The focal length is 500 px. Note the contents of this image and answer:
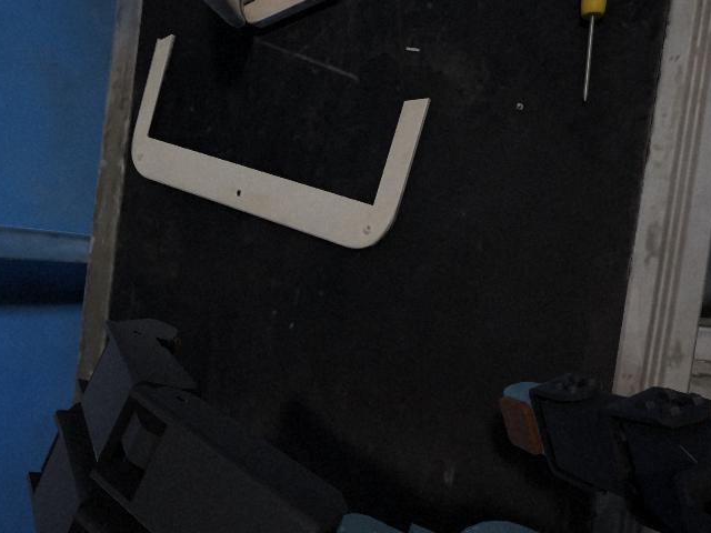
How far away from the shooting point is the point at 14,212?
1.567 feet

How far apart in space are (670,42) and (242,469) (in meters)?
0.291

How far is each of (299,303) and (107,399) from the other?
240 millimetres

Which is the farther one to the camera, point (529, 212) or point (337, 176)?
point (337, 176)

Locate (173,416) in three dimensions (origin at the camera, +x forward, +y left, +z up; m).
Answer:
(0.102, 0.036, -0.030)

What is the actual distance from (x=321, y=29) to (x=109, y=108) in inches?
8.85

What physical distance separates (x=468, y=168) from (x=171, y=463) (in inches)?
9.94

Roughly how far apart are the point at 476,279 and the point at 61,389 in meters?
0.461

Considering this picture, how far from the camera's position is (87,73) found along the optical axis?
52.5 cm

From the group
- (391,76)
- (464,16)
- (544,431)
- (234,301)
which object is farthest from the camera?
(234,301)

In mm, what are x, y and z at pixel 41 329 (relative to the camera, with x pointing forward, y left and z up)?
(512, 309, -62)

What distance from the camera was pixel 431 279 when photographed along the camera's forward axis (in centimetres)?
31.5

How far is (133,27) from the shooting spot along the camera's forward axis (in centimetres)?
45.3

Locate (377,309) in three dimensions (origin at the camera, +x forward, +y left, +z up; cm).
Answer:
(33.3, -1.5, -2.8)

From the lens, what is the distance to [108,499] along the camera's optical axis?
114 millimetres

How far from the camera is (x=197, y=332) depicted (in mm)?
407

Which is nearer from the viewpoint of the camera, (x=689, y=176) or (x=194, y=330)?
(x=689, y=176)

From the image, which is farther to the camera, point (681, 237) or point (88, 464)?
point (681, 237)

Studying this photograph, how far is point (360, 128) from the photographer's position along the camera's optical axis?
343 mm

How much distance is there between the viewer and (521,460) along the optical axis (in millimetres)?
286

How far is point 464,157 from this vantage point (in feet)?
1.010

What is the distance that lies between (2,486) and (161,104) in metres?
0.392

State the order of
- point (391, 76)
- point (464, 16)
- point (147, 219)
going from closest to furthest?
point (464, 16) < point (391, 76) < point (147, 219)
